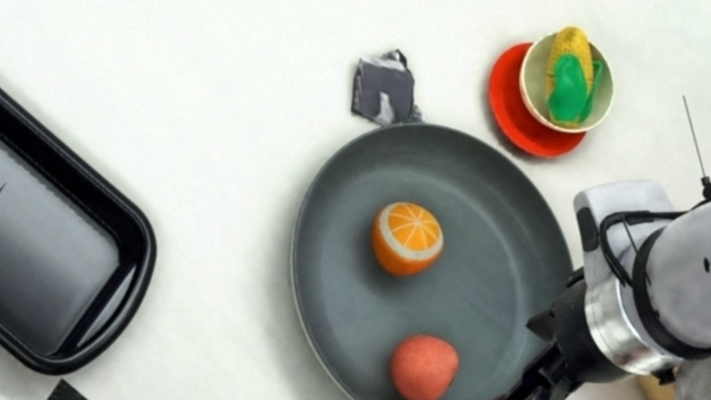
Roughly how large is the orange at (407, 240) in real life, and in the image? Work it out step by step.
Actual size ~ 5.6 cm
Edges: (407, 202), (407, 275)
Apparent size = 275 - 202 = 73 px
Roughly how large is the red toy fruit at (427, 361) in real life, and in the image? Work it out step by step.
Actual size ~ 5.1 cm
Edges: (398, 391), (446, 343)
Apparent size = sqrt((446 - 398)**2 + (391 - 343)**2) = 68 px
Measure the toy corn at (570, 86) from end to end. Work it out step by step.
Actual size ~ 7.7 cm
Edges: (563, 125), (582, 30)
Apparent size = sqrt((582 - 563)**2 + (125 - 30)**2) = 97 px
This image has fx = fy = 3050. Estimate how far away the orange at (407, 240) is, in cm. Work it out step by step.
Distance = focal length * actual size / apparent size = 3050 * 5.6 / 73 = 234.0 cm
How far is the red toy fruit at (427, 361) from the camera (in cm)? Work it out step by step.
Distance = focal length * actual size / apparent size = 3050 * 5.1 / 68 = 228.7 cm
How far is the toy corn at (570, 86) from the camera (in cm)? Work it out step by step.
Distance = focal length * actual size / apparent size = 3050 * 7.7 / 97 = 242.1 cm
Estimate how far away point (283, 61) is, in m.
2.36
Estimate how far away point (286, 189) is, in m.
2.33
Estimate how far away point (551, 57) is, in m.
2.44
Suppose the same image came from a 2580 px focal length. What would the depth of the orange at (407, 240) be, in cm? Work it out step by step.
Distance = focal length * actual size / apparent size = 2580 * 5.6 / 73 = 197.9 cm
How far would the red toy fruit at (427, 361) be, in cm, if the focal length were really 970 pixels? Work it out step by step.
Distance = focal length * actual size / apparent size = 970 * 5.1 / 68 = 72.8 cm
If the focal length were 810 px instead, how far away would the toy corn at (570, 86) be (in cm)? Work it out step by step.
Distance = focal length * actual size / apparent size = 810 * 7.7 / 97 = 64.3 cm
